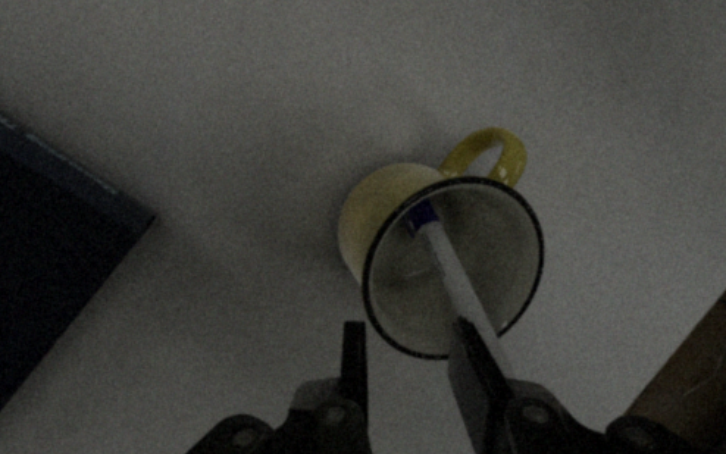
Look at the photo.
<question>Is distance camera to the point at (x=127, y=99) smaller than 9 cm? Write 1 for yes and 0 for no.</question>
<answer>0</answer>
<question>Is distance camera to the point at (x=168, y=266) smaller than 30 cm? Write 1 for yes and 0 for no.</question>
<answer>1</answer>
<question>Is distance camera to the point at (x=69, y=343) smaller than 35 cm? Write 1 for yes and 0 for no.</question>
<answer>1</answer>
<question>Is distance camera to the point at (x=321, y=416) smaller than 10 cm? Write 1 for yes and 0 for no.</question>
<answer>1</answer>
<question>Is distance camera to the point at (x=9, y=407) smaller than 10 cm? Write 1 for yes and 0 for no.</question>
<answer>0</answer>
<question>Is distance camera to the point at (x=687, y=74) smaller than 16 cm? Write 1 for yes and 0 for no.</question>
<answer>0</answer>
